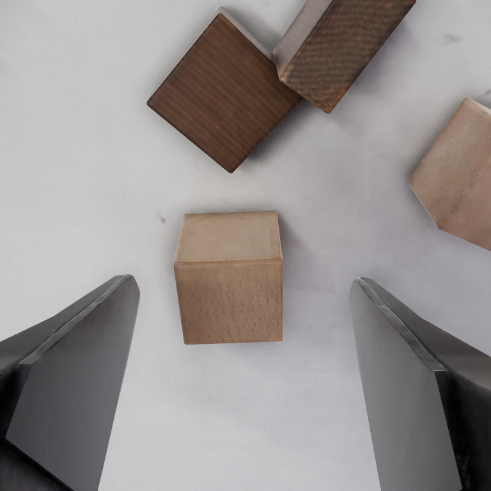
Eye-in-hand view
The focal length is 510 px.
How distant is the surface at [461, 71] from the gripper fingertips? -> 3.3 in away.
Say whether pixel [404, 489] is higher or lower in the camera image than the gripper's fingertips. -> Pixel [404, 489] is lower in the camera image.
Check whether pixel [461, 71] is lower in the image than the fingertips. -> No.
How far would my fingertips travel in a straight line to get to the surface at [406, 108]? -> approx 2.7 in
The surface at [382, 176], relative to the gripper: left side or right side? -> The surface at [382, 176]? right.
